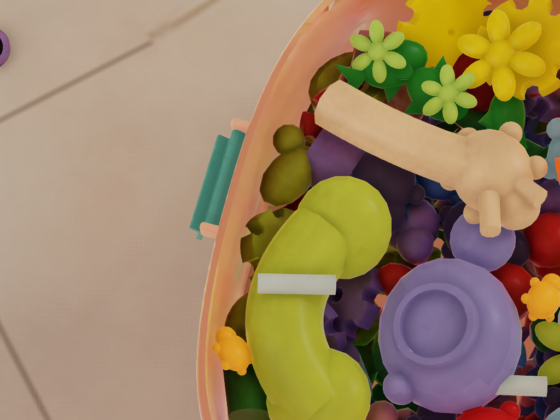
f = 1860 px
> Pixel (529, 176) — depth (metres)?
1.080
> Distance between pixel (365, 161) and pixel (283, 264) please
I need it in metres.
0.096
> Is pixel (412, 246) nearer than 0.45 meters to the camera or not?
nope
